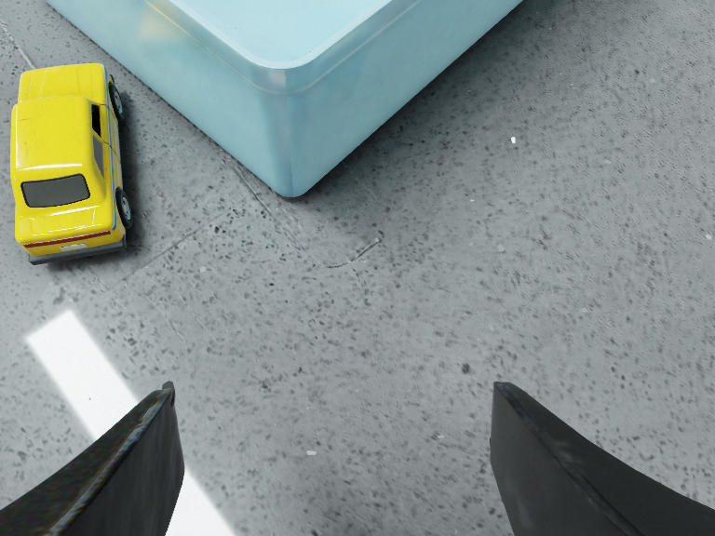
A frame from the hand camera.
Operator: which of the spot at pixel (x=485, y=128) and the yellow toy car @ (x=68, y=128) does the camera see from farther away
Answer in a sentence.
Robot: Ranking the spot at pixel (x=485, y=128) and the yellow toy car @ (x=68, y=128) by depth, the farther comes out as the spot at pixel (x=485, y=128).
Operator: Which is farther from the spot the photo was taken from, the spot at pixel (x=576, y=341) or the spot at pixel (x=396, y=506)? Answer in a sentence.
Robot: In this photo, of the spot at pixel (x=576, y=341) and the spot at pixel (x=396, y=506), the more distant one is the spot at pixel (x=576, y=341).
Operator: What's the 3D distance the yellow toy car @ (x=68, y=128) to the spot at pixel (x=258, y=148)? Round it. Answer in a sentence.
Robot: The yellow toy car @ (x=68, y=128) and the spot at pixel (x=258, y=148) sit about 8 centimeters from each other.
